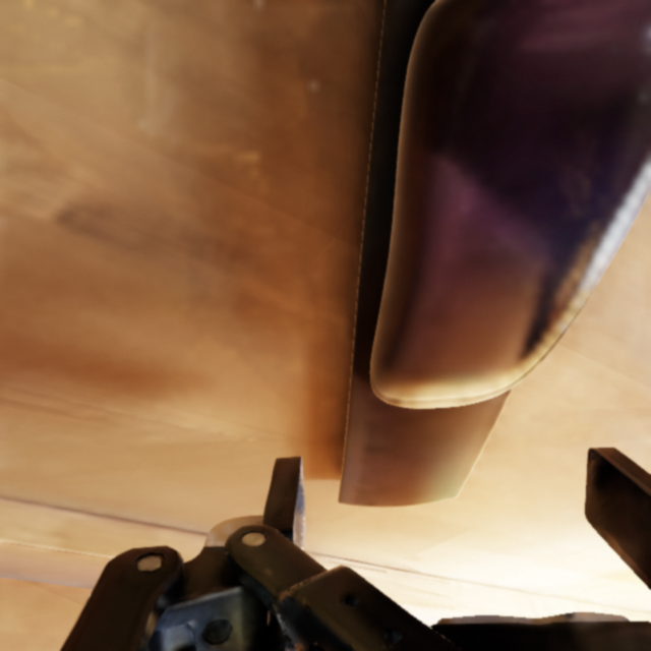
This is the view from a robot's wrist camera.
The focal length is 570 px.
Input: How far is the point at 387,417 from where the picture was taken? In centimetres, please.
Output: 16 cm
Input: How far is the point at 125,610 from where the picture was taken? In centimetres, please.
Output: 9 cm
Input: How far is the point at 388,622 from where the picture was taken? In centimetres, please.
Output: 8 cm
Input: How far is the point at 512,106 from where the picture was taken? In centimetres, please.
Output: 7 cm
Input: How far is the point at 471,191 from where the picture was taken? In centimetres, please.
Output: 8 cm
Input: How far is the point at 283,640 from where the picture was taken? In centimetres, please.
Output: 11 cm
